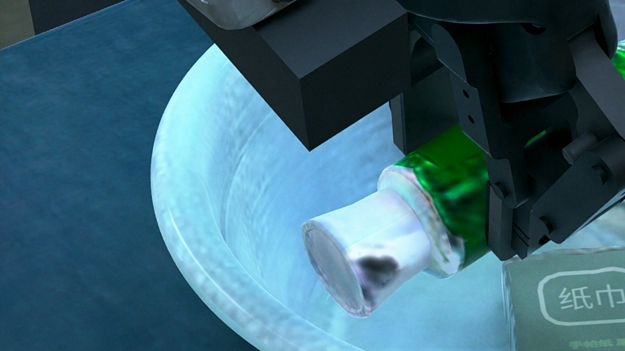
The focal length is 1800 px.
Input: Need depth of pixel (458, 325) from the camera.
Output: Approximately 599 mm.
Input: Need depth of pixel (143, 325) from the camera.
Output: Approximately 619 mm.
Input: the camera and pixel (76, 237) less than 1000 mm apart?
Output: Yes.
